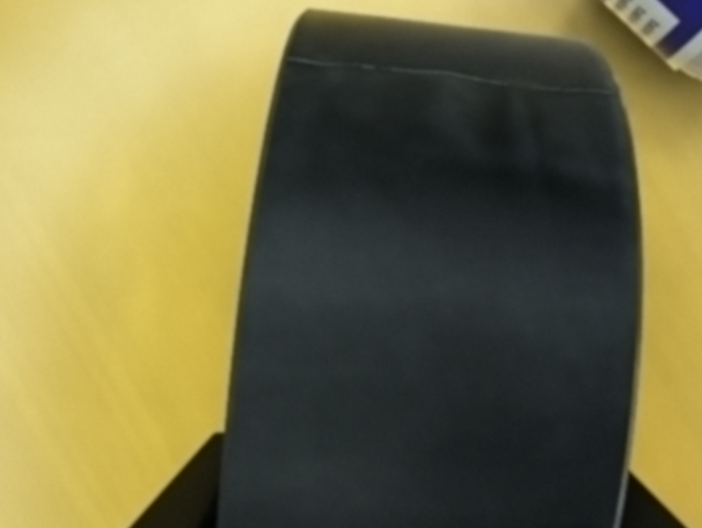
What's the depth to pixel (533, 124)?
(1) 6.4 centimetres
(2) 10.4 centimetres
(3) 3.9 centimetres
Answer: 2
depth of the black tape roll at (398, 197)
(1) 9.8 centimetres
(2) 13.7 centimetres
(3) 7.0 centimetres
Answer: 1
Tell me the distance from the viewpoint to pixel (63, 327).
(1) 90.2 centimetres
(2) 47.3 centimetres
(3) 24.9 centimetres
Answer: 3
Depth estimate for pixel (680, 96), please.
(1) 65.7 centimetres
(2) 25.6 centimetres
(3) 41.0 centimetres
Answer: 2
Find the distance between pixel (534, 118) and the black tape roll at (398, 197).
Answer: 2.3 centimetres.
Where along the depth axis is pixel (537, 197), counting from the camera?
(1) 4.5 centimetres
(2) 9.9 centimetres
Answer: 2
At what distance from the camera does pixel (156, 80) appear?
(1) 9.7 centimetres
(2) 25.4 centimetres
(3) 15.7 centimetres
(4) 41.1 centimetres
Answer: 2
